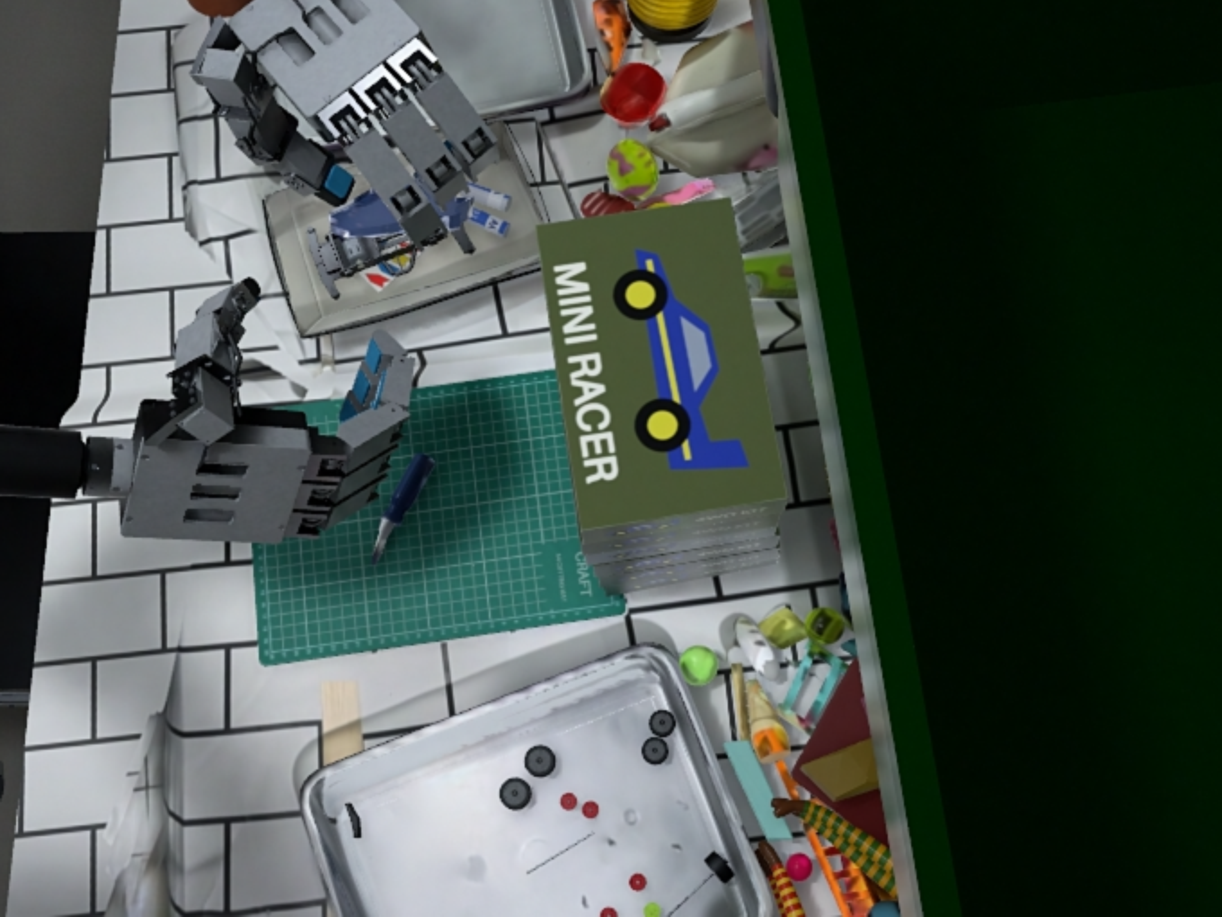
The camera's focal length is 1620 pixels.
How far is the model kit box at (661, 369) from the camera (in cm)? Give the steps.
Real size ≈ 23.6 cm
Endpoints: (636, 210), (686, 528)
Apparent size = sqrt((686 - 636)^2 + (528 - 210)^2) = 322 px
Depth = focal length * real size / apparent size = 1620 * 23.6 / 322 = 118.7 cm
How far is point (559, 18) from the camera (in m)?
1.522
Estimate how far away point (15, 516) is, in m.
1.734
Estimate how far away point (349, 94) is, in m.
1.120
